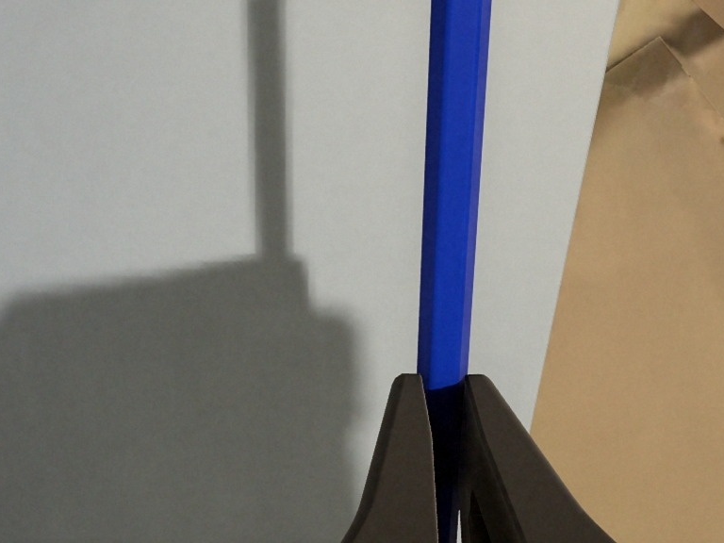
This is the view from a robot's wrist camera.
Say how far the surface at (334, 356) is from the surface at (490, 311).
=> 3.4 centimetres
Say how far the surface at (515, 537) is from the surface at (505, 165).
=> 10.8 centimetres
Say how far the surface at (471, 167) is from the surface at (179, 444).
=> 12.5 centimetres
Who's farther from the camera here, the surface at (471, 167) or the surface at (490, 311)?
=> the surface at (490, 311)
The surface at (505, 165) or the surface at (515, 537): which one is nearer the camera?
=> the surface at (515, 537)
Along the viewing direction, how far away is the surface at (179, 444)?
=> 21.8 centimetres
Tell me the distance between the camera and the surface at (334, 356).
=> 21.0 centimetres
